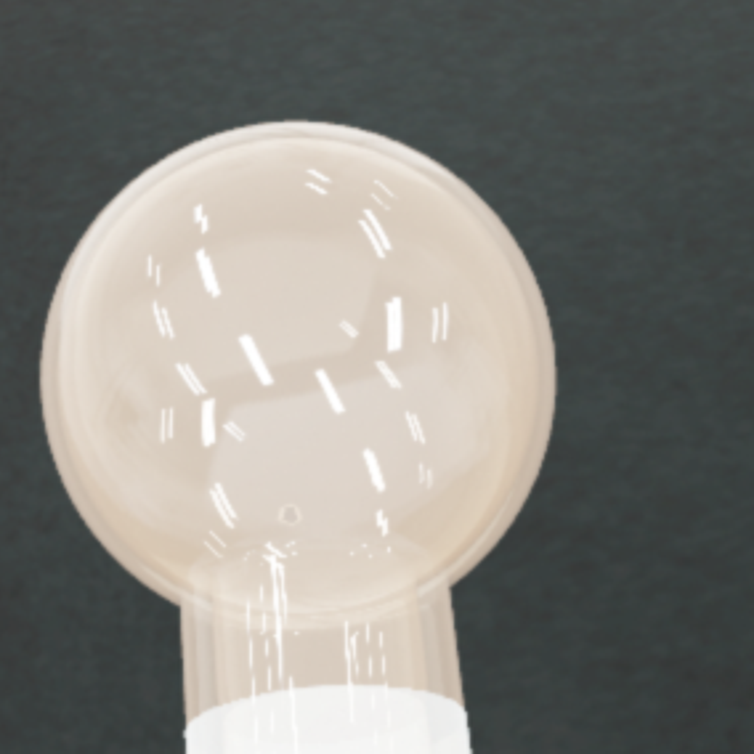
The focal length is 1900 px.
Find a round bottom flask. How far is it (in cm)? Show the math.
Location: (338, 394)
Opposite edges: (47, 438), (549, 438)
Apparent span = 549 - 47 = 502 px
Physical span ~ 4.5 cm
Depth = focal length * physical span / apparent span = 1900 * 4.5 / 502 = 17.0 cm
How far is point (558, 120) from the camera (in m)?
0.23
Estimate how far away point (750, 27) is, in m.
0.24
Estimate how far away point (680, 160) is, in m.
0.23
